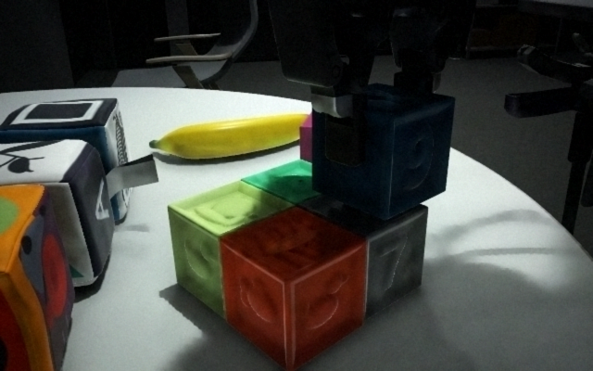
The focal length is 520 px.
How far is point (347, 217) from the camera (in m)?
0.290
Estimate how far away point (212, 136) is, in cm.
50.5
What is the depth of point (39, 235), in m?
0.232
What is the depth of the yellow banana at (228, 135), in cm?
52.0
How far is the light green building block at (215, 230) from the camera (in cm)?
31.8
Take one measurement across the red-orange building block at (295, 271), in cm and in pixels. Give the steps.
True size ≈ 8.3 cm
Endpoints: (290, 209), (303, 364)
Size in pixels = √((303 - 290)² + (364 - 209)²) = 156 px
